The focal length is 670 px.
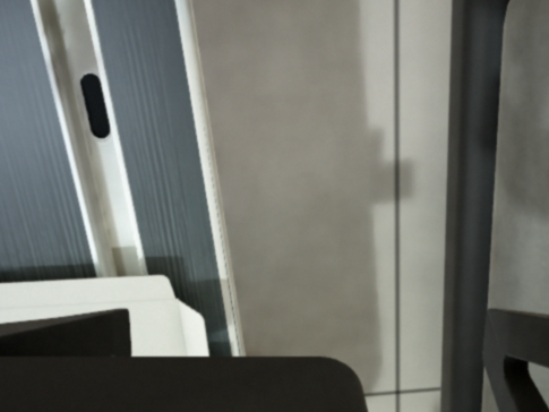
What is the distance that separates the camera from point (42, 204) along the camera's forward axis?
27.7 centimetres

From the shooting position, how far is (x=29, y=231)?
28.2 centimetres

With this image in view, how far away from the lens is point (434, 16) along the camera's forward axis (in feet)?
1.636

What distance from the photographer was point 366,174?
1.790 feet

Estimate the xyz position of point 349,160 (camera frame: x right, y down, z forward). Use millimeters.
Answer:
(61, -37, 540)

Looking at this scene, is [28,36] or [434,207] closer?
[28,36]

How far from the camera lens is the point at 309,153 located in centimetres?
53.7

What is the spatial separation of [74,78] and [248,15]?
251 mm

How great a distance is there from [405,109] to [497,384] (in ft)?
1.277

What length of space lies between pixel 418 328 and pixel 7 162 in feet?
1.411

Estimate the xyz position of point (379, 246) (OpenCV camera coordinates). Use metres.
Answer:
(0.090, 0.034, 0.571)

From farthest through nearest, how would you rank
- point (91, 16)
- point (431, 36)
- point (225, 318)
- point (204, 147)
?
point (431, 36) > point (225, 318) > point (204, 147) > point (91, 16)

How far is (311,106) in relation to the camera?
0.522 metres

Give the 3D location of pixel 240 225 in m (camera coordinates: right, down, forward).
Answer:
(-0.028, 0.017, 0.559)

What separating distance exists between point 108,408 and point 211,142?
19.7 cm

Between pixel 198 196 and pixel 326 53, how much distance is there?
0.265m

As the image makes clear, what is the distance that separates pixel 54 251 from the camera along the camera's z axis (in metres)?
0.286

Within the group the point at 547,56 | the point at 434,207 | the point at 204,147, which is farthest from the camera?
the point at 434,207

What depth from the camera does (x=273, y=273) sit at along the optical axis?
22.74 inches

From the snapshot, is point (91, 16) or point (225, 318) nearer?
point (91, 16)

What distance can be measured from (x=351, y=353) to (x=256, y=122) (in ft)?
0.769

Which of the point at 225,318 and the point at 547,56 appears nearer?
the point at 225,318

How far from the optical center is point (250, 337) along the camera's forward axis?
0.602m
